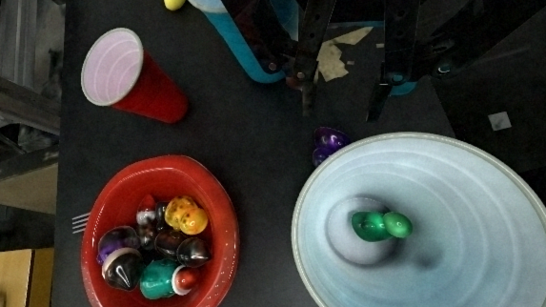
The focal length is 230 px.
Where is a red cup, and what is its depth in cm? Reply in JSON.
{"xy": [121, 84], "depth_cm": 26.1}
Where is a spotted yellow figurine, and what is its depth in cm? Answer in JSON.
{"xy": [195, 217], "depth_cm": 22.0}
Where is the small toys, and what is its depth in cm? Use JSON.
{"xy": [128, 274], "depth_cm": 20.5}
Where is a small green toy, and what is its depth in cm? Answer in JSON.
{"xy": [365, 224], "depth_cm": 18.2}
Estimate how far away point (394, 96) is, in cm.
22.0
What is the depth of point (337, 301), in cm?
11.2
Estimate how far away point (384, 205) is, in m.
0.202
